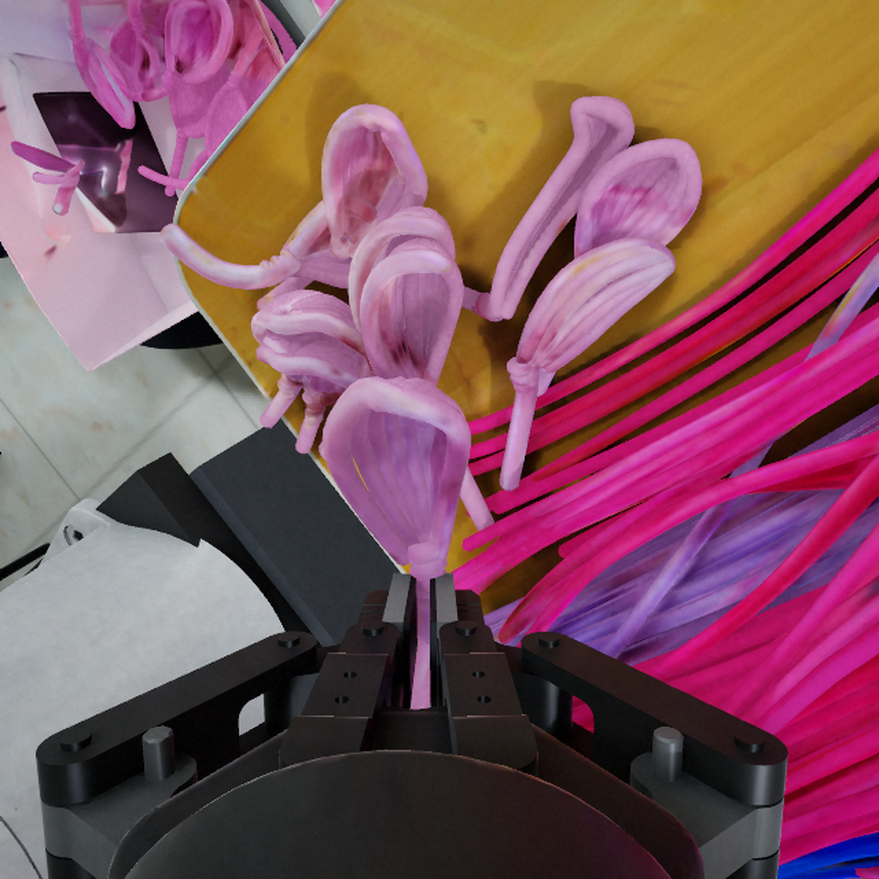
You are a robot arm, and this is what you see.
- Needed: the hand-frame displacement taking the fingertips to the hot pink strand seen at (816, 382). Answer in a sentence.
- I'd say 112 mm right, 63 mm up and 17 mm forward.
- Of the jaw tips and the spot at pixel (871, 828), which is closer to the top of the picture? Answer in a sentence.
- The jaw tips are nearer the top of the picture than the spot at pixel (871, 828).
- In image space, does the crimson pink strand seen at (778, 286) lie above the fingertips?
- Yes.
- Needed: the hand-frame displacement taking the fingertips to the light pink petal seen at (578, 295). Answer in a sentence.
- I'd say 51 mm right, 89 mm up and 56 mm forward.
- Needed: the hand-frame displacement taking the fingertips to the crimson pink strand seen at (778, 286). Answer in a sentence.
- I'd say 113 mm right, 91 mm up and 48 mm forward.
